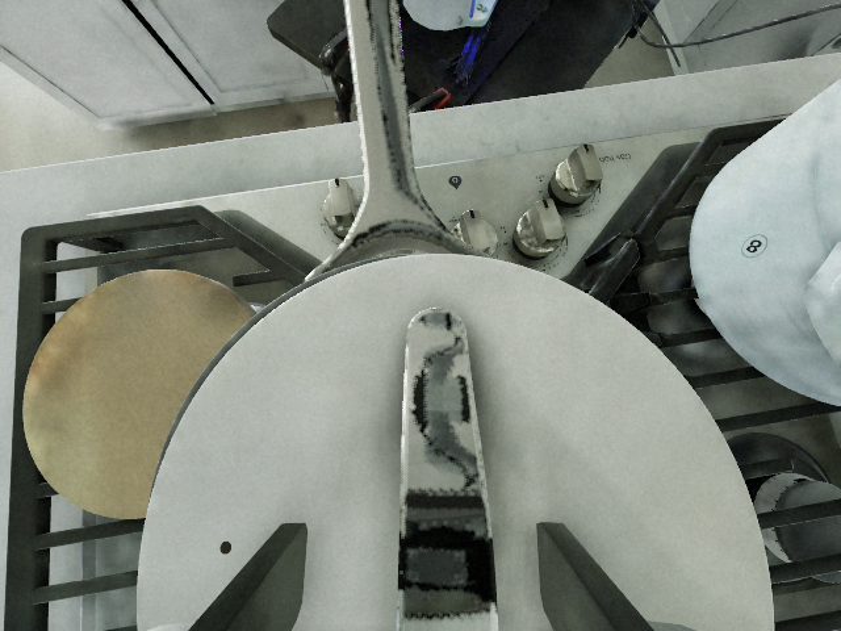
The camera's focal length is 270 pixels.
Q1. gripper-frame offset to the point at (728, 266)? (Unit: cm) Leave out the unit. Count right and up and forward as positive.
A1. 20.8, 11.4, 8.9

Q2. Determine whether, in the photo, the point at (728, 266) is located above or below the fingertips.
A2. Above.

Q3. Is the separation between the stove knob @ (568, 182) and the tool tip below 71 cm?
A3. Yes.

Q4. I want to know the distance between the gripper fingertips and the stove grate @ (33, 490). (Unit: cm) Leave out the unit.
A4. 31.9

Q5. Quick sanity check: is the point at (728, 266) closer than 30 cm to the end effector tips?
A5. Yes.

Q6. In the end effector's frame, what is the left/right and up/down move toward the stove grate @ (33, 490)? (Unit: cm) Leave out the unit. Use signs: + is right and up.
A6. -28.8, -4.6

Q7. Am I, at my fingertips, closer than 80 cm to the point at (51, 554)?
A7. Yes.

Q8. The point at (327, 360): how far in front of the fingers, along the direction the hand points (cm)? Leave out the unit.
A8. 1.1

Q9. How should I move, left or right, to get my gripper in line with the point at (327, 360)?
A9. left

